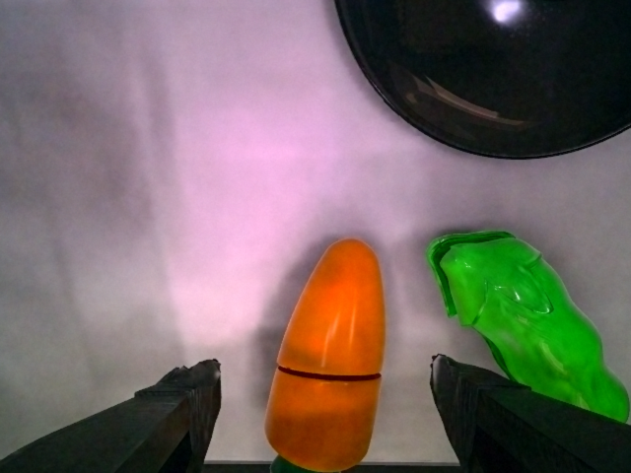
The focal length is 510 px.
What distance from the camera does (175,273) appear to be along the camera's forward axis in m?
0.17

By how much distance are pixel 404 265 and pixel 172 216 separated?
78 millimetres

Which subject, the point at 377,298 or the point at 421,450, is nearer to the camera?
the point at 377,298

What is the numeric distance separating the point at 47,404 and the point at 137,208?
0.281 ft

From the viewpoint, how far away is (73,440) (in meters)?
0.09

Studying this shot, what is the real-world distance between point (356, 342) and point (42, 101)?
115mm

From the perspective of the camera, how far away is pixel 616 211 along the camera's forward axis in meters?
0.17

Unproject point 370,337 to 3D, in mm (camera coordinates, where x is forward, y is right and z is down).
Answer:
(149, 16, 29)

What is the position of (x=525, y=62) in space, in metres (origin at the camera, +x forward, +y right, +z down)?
(0.139, 0.056, -0.047)

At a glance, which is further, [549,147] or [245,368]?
[245,368]

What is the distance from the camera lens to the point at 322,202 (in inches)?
6.39

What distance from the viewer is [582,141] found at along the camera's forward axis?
6.00 inches

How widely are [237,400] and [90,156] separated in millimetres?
100

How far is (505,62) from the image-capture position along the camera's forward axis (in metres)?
0.14

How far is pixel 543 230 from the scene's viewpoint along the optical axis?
171 mm

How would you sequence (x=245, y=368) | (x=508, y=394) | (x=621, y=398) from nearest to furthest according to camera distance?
(x=508, y=394) → (x=621, y=398) → (x=245, y=368)

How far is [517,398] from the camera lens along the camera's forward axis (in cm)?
10.9

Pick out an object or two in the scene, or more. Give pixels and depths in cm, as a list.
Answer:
- green pea pod (547, 327): 14.6 cm
